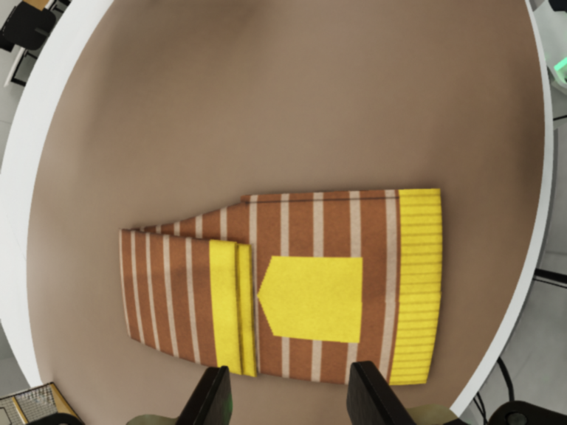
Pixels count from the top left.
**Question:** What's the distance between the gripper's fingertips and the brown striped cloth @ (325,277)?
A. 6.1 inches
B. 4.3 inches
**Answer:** B.

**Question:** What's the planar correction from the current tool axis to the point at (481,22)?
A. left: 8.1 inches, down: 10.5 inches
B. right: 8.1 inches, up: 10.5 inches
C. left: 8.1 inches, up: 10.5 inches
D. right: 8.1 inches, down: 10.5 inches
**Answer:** B.

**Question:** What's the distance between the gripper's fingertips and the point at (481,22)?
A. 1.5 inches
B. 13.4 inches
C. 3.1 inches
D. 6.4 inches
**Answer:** B.

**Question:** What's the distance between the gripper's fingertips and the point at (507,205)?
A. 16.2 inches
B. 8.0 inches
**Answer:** B.

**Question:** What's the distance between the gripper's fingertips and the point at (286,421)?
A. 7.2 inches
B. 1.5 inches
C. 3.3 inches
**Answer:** A.

